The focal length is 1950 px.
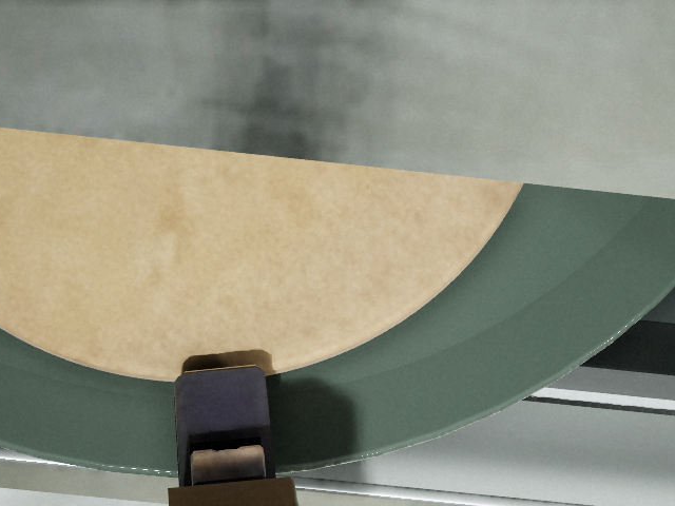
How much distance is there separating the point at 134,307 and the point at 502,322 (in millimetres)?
93

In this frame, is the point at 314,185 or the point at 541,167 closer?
the point at 541,167

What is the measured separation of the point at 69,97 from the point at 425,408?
11.60 inches

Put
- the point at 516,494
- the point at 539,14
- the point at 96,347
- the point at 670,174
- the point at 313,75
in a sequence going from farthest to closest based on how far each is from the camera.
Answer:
the point at 516,494 > the point at 96,347 > the point at 670,174 > the point at 313,75 > the point at 539,14

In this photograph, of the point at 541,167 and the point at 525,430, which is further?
the point at 525,430

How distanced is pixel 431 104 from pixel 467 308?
0.305m

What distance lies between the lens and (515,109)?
189 mm

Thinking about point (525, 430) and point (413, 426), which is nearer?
point (413, 426)

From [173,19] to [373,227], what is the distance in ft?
1.036

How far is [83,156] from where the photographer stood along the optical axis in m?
0.488

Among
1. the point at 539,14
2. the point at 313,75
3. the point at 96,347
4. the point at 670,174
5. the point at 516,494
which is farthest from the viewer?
the point at 516,494

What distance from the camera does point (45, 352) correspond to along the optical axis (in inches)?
19.10

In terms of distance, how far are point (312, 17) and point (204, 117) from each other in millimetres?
35

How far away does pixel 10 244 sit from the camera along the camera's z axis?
0.482 metres

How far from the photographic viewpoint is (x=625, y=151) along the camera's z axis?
0.200 m

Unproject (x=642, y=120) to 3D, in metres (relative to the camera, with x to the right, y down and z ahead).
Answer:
(0.030, -0.013, 0.189)

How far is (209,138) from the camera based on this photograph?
20.9 cm

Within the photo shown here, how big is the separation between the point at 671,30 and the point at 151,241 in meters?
0.328

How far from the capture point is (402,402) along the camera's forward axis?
48.5 cm

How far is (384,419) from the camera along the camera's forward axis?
0.484 m

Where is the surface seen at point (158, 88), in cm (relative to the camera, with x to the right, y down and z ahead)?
(-1.8, -1.6, 19.4)

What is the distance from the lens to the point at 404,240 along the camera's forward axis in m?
0.488

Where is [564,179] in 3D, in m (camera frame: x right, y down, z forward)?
(0.025, -0.008, 0.212)
